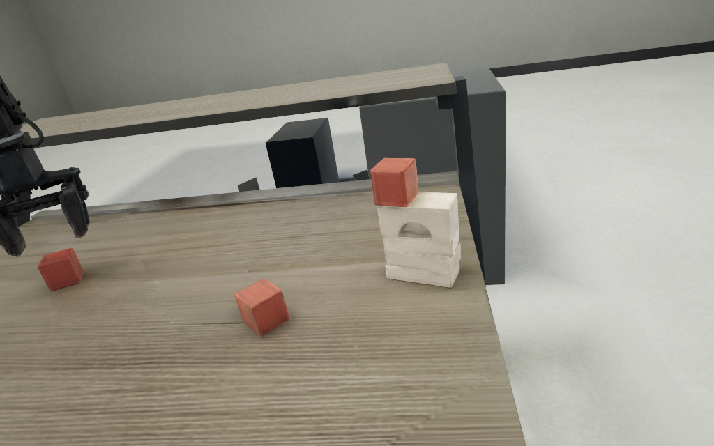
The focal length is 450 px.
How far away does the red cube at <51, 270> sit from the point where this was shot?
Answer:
Approximately 46.7 cm.
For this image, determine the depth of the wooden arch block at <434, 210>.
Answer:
Approximately 34.9 cm.
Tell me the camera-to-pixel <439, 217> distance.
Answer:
Approximately 35.0 cm.
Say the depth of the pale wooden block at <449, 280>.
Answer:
Approximately 37.6 cm.
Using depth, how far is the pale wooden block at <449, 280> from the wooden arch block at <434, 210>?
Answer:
Approximately 6.6 cm.
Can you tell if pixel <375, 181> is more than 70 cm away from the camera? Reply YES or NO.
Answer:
NO.
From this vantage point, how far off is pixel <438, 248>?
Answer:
Approximately 36.8 cm.
